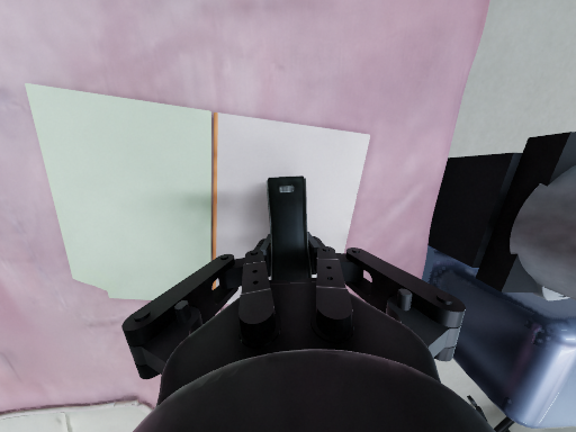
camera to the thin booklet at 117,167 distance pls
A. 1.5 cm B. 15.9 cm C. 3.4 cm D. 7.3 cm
B
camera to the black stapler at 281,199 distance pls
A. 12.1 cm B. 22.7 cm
A
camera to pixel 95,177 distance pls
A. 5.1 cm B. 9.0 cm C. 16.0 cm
C
